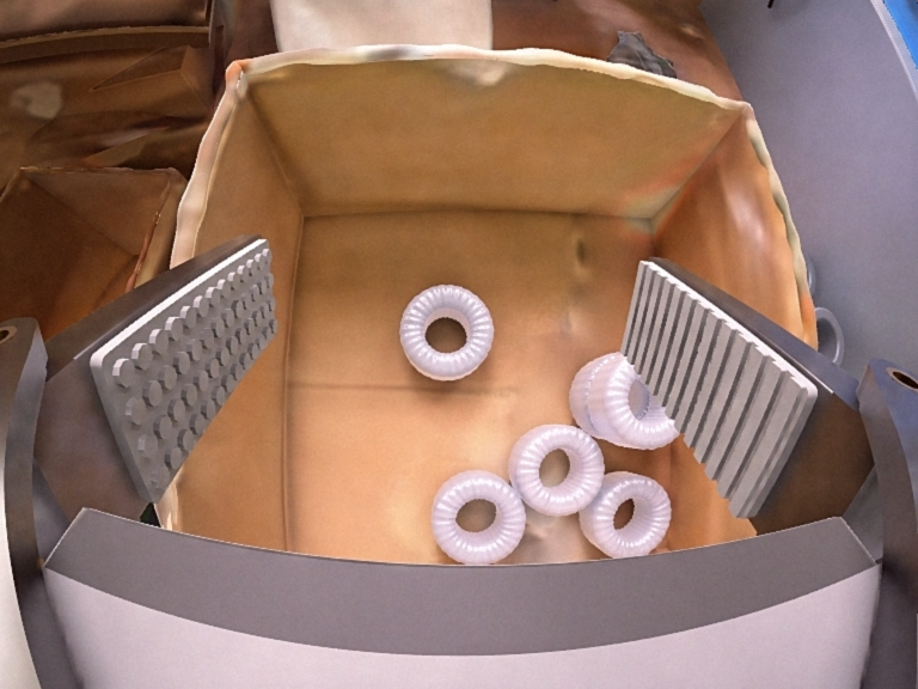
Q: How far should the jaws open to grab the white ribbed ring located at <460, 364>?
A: 65 mm
